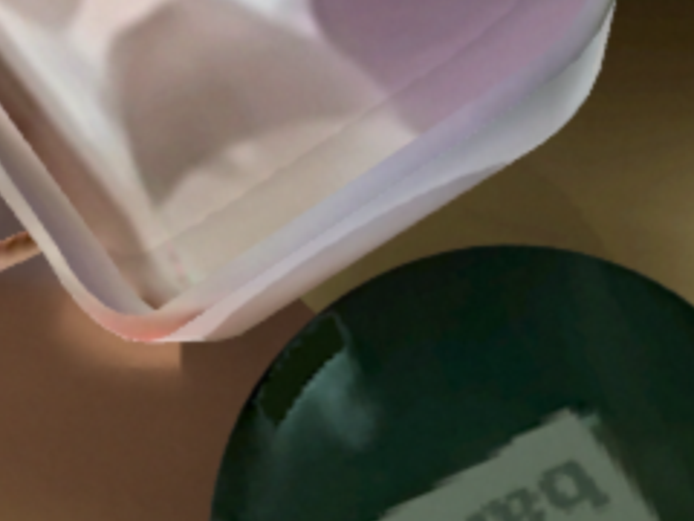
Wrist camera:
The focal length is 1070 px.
| greater camera distance (the point at (39, 30), the point at (510, 395)) | The point at (39, 30). |
| the point at (559, 397) depth value | 13.8 centimetres. |
| range delta the point at (281, 273) minus the point at (495, 287) | 2.1 centimetres. |
| the point at (542, 4) vs the point at (565, 386) closest | The point at (565, 386). |
| Distance (the point at (559, 397), the point at (495, 287)) | 1.7 centimetres. |
